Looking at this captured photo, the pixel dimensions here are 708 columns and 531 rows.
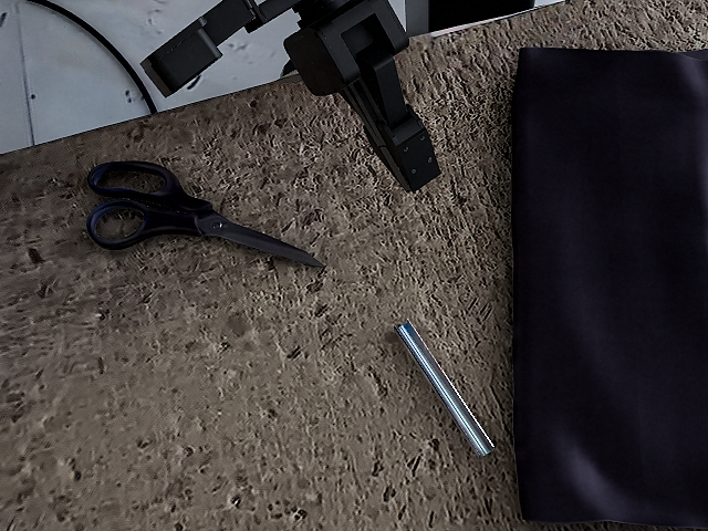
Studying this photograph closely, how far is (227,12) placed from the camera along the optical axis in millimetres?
624

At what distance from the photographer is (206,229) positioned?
0.81m

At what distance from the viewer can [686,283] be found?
2.433 ft

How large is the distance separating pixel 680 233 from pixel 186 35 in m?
0.41

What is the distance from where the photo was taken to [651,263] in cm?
75.4

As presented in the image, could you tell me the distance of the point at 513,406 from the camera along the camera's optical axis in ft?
2.33

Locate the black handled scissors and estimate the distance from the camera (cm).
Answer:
(172, 196), 82.3 cm

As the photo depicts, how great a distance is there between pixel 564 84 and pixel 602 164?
0.09 metres

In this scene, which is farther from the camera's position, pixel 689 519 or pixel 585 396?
pixel 585 396

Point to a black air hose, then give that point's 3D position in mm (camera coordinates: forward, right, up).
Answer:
(75,18), at (2078, -593, 527)

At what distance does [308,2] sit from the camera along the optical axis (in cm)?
64.6

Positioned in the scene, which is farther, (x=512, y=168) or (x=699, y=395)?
(x=512, y=168)

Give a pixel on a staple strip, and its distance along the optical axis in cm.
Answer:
(419,349), 75.3 cm

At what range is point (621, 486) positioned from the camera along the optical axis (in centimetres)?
67.6

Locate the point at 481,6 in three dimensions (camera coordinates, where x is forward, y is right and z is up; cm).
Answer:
(129.7, 17.0, 34.5)

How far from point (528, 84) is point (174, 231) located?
1.078ft

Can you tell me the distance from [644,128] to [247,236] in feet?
1.12

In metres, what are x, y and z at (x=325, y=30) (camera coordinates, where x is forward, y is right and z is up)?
(0.626, -0.018, 0.151)

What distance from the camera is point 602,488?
0.67 m
